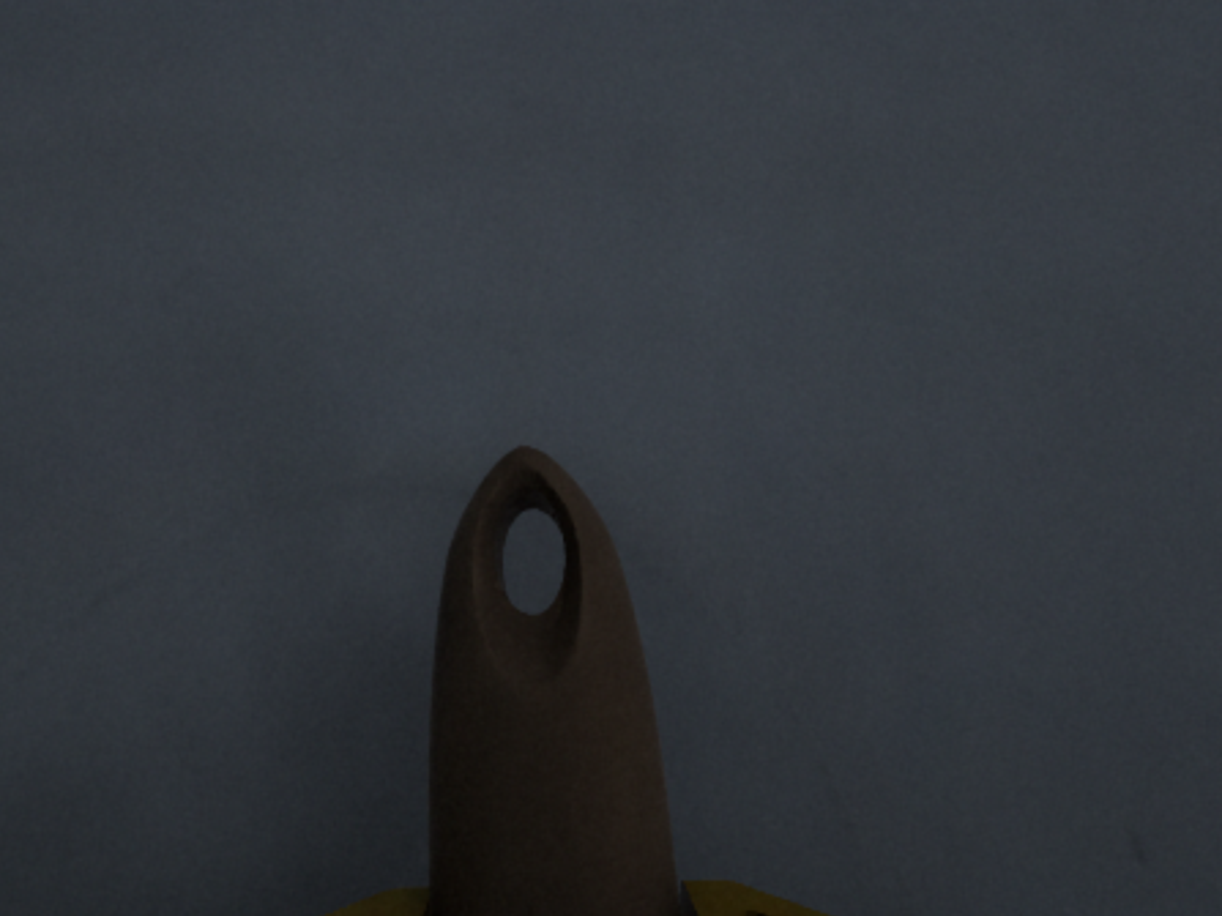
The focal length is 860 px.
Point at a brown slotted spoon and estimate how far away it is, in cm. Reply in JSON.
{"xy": [539, 906], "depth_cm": 7.5}
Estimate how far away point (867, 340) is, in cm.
16.2
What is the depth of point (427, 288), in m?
0.167
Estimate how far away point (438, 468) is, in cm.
15.4
